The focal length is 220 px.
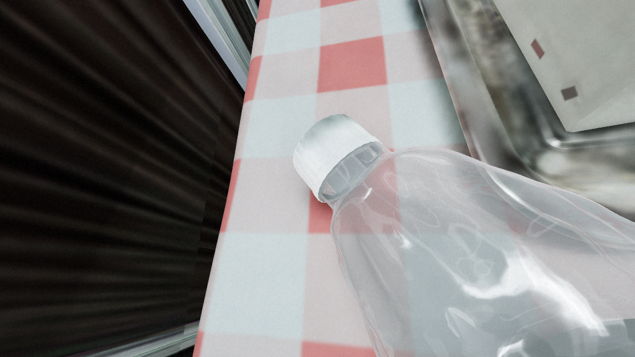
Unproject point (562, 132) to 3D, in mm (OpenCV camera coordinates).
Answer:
(101, -19, 92)

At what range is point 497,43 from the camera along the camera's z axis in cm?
11.7

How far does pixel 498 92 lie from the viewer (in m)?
0.106

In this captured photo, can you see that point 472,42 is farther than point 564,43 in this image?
Yes

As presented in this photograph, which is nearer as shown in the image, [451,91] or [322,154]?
[322,154]

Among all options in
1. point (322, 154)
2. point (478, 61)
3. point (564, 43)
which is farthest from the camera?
point (478, 61)

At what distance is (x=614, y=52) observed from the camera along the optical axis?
0.073 meters

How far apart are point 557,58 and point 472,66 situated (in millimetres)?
32

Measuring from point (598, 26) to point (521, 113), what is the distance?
0.108ft

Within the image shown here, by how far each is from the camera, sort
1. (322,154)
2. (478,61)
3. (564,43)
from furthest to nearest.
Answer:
(478,61) → (564,43) → (322,154)

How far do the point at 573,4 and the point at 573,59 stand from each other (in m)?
0.020

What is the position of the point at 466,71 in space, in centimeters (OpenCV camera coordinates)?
(6.4, -4.6, 9.7)

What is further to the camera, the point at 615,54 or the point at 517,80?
the point at 517,80

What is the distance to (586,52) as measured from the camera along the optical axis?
81 millimetres

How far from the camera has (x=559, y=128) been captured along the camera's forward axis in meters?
0.093

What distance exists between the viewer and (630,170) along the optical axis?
0.083 m

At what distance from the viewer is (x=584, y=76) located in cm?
8.3

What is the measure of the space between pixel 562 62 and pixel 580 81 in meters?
0.012

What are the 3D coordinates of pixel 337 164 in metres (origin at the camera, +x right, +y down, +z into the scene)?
(0.005, -0.004, 0.063)

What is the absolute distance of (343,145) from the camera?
0.212ft

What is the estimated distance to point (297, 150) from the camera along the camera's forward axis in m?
0.071

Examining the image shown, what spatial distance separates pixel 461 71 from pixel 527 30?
0.144 feet
